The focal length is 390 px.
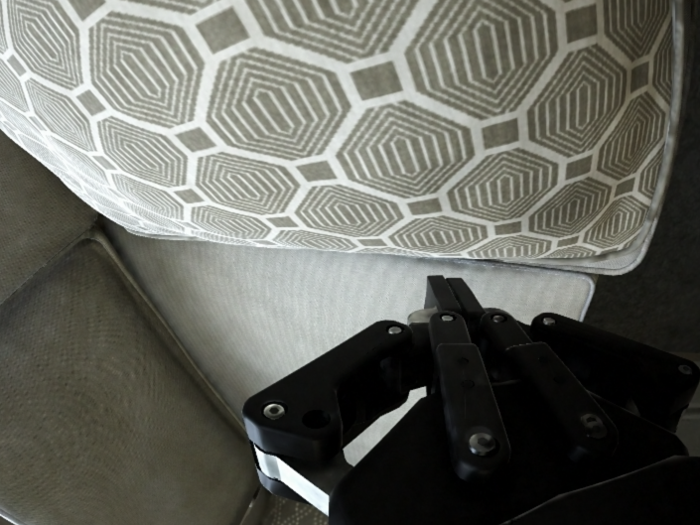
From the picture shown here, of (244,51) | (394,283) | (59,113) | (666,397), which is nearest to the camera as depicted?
(666,397)

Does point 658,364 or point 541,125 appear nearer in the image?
point 658,364

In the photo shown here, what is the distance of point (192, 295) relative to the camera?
1.720 ft

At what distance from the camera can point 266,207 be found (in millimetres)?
169

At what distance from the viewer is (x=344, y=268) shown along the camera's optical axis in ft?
1.251

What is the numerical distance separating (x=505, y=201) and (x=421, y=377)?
0.081 metres

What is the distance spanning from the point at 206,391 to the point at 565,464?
79.1 centimetres

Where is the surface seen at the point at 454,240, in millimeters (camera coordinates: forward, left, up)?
(185, -51, 11)

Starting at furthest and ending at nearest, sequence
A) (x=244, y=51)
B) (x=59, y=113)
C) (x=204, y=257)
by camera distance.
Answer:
(x=204, y=257), (x=59, y=113), (x=244, y=51)

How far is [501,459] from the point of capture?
0.199 feet

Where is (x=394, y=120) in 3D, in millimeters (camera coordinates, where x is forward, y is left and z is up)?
(116, -14, 44)

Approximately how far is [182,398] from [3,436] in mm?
347

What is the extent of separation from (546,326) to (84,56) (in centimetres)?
17.3

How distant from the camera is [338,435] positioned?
77 mm

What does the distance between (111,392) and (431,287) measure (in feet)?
1.909

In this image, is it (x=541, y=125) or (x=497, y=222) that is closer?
(x=541, y=125)

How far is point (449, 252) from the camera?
7.96 inches

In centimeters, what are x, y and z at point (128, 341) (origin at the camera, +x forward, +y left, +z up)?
(54.4, 35.0, -12.6)

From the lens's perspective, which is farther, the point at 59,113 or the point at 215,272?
the point at 215,272

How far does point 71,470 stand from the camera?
0.455 metres

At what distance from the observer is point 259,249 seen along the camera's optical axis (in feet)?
1.369

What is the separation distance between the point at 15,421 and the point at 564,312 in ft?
2.299

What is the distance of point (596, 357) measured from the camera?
3.90 inches
